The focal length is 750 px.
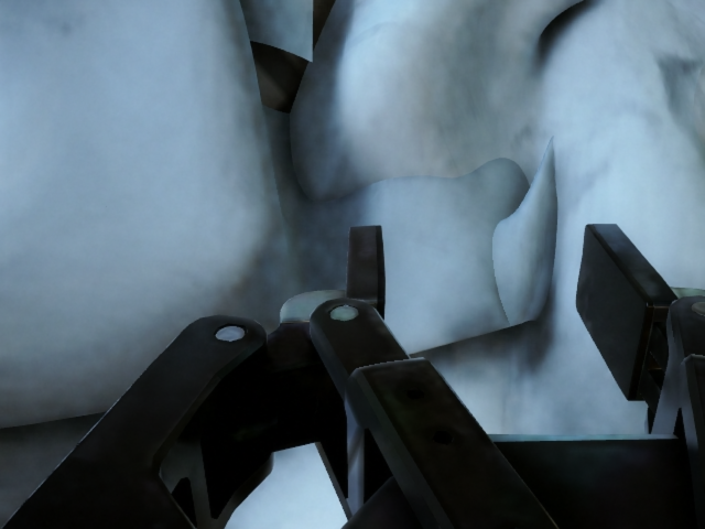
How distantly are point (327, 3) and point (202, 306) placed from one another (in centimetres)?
10.4

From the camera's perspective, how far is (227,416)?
12.1 centimetres

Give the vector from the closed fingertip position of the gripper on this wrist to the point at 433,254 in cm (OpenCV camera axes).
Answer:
(-0.6, -0.2, 3.2)

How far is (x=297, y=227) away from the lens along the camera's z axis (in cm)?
20.9

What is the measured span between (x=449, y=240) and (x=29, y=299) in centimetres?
10.7

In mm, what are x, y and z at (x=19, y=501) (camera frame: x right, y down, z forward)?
(-86, 61, 194)

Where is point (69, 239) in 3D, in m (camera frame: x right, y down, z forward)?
(-0.063, -0.005, 0.166)

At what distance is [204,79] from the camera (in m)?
0.172

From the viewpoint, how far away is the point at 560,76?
22.8 cm

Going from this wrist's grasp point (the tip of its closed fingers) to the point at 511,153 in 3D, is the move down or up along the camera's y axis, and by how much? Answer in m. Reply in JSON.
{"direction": "up", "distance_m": 0.033}

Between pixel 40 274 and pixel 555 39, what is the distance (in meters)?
0.160

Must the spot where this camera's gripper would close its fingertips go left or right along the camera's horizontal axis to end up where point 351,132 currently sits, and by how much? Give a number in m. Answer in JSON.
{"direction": "left", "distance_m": 0.029}

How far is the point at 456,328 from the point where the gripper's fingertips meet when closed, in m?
0.032

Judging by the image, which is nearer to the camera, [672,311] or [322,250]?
[672,311]

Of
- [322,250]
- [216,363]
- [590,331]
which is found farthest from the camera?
[322,250]

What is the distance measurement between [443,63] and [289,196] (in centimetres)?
5.6

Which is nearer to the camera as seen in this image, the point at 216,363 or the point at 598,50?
the point at 216,363

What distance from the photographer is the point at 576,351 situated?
8.40 inches

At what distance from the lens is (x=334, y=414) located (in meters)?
0.126

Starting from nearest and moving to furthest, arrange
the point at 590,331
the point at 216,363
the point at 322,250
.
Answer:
the point at 216,363
the point at 590,331
the point at 322,250

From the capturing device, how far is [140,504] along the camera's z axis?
0.283ft

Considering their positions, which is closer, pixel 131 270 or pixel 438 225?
pixel 131 270

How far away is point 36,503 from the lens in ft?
0.281

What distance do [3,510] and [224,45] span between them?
130 millimetres

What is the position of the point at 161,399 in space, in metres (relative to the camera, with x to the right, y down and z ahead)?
(-0.026, 0.019, 0.104)

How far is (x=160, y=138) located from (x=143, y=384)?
3.18 inches

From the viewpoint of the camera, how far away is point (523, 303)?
8.20 inches
